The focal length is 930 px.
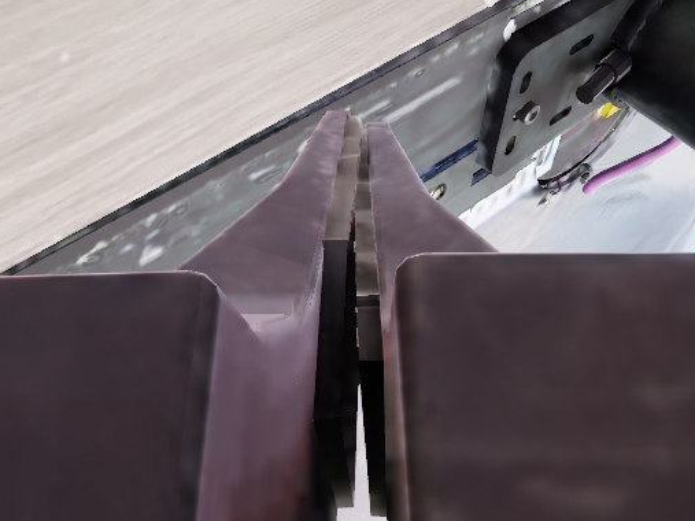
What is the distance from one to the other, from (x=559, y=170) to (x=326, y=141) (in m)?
0.40

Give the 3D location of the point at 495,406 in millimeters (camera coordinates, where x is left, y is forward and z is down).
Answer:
(-6, 35, 6)

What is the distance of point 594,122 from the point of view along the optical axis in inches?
19.51

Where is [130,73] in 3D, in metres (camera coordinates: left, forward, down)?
(0.055, 0.238, -0.048)

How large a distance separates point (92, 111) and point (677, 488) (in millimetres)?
223

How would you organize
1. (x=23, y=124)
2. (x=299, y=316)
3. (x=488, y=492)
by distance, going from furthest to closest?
(x=23, y=124)
(x=299, y=316)
(x=488, y=492)

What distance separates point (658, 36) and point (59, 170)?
264 millimetres

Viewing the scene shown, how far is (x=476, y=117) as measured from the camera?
1.258 ft

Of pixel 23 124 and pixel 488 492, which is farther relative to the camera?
pixel 23 124

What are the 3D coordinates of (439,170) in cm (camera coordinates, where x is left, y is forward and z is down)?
(-3.8, 38.7, -3.7)

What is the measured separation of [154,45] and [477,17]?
0.15 metres

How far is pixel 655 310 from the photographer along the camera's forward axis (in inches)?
1.44

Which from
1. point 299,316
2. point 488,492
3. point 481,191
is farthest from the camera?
point 481,191

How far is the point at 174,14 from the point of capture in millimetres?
235

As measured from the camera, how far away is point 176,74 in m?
0.25

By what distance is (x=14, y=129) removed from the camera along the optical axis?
224 mm

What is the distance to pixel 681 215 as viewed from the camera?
2.446 feet

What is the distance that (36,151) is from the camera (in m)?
0.23

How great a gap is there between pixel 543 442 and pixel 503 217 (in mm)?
445

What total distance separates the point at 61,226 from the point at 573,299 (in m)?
0.24

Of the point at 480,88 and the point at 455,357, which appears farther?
the point at 480,88

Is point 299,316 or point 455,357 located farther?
point 299,316

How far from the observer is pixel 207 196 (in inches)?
11.50
